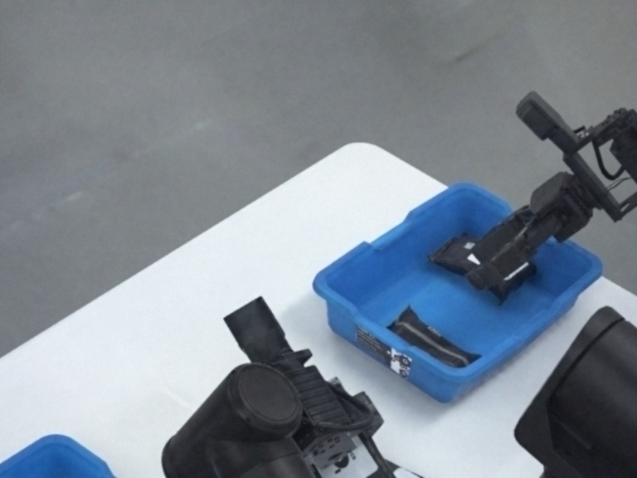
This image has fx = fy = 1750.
Order the spot at pixel (589, 388) and the spot at pixel (290, 129) by distance to the camera: which is closest?
=> The spot at pixel (589, 388).
How far does the camera sit from the spot at pixel (499, 131)?
=> 3.88 m.
For the spot at pixel (28, 260) and the spot at pixel (476, 405), how much farther from the camera is the first?
=> 1.27 m.
In terms of depth, which comes first from the camera: the spot at pixel (381, 181) or the spot at pixel (294, 71)?
=> The spot at pixel (381, 181).
How far would I have to move to get from the spot at pixel (381, 181) to the spot at pixel (290, 129) in a straight line?
=> 1.40 m.
